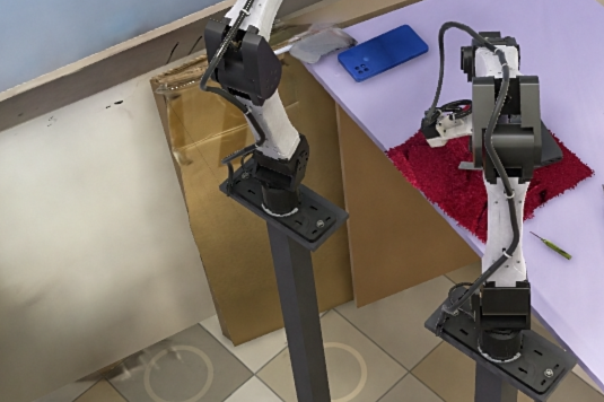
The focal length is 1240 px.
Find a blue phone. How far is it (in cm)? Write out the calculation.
Position in the image: (397, 41)
Opposite edges: (345, 69), (419, 36)
Span in the image = √((419 − 345)² + (69 − 36)²) = 81 px
Real span ≈ 16.5 cm
Depth = focal length × real span / span in the image = 1240 × 16.5 / 81 = 252.6 cm
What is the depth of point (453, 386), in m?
2.890
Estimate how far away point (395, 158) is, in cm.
222.0
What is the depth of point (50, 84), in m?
2.345
